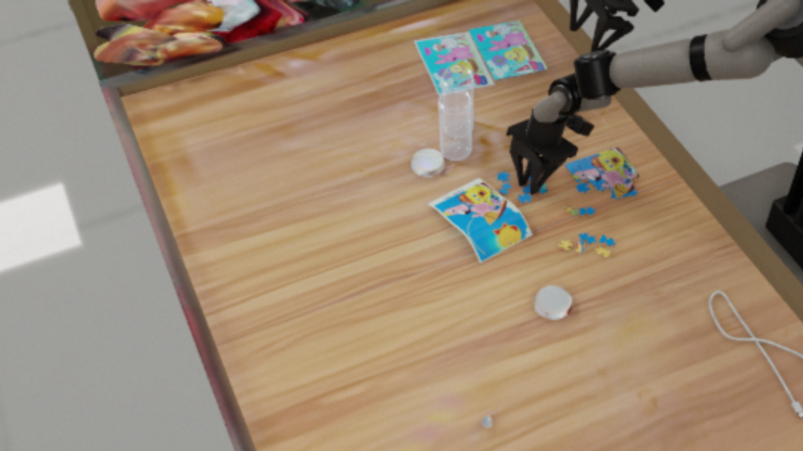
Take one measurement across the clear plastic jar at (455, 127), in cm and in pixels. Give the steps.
Actual span ≈ 12.3 cm
Edges: (455, 88), (455, 160)
Apparent span = 160 − 88 = 72 px
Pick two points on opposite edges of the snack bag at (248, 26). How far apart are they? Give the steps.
Actual span ≈ 11.0 cm
Edges: (229, 41), (275, 6)
Apparent span = √((275 − 229)² + (41 − 6)²) = 58 px
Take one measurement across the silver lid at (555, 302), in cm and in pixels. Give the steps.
Actual span ≈ 5.7 cm
Edges: (533, 302), (572, 302)
Apparent span = 572 − 533 = 39 px
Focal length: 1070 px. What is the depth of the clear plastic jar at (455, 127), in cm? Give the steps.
Distance = focal length × actual span / apparent span = 1070 × 12.3 / 72 = 182.8 cm
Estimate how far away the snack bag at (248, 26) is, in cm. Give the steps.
Distance = focal length × actual span / apparent span = 1070 × 11.0 / 58 = 202.9 cm
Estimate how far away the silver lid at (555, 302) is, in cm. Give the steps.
Distance = focal length × actual span / apparent span = 1070 × 5.7 / 39 = 156.4 cm
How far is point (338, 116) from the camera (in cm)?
189.0
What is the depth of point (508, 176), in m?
1.784
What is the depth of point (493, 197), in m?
1.737
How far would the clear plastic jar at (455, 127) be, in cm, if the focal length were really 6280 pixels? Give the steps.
Distance = focal length × actual span / apparent span = 6280 × 12.3 / 72 = 1072.8 cm
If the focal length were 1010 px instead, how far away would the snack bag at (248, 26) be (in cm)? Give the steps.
Distance = focal length × actual span / apparent span = 1010 × 11.0 / 58 = 191.6 cm
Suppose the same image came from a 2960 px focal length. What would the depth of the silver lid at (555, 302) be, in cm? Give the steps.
Distance = focal length × actual span / apparent span = 2960 × 5.7 / 39 = 432.6 cm
